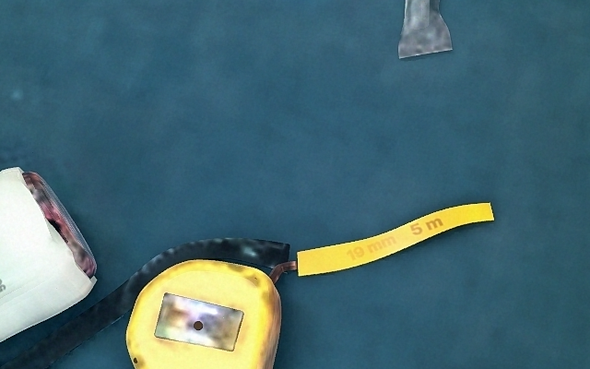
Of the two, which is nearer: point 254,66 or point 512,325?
point 512,325

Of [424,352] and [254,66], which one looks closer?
[424,352]

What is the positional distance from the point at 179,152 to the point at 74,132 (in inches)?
2.05

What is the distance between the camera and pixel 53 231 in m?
0.565

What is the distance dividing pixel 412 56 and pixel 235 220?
11.0 centimetres

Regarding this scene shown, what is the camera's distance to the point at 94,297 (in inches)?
24.15

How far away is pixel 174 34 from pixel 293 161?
0.291 ft

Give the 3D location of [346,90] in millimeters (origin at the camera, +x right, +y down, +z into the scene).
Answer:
(23, -43, 632)

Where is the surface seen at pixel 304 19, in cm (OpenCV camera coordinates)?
(0.5, -7.7, 64.8)

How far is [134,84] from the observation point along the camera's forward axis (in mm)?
648

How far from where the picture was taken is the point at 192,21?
65.6 centimetres

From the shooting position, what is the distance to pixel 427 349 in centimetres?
58.4

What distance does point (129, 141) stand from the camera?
0.638 metres

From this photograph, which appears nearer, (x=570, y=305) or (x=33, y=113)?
(x=570, y=305)

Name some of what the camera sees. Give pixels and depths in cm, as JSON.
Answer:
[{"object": "thin translucent strip", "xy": [425, 40], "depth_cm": 62.9}, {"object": "yellow tape measure", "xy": [210, 310], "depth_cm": 56.8}]

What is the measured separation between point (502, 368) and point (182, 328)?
0.134 m

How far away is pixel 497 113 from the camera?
61.7cm

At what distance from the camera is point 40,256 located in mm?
561
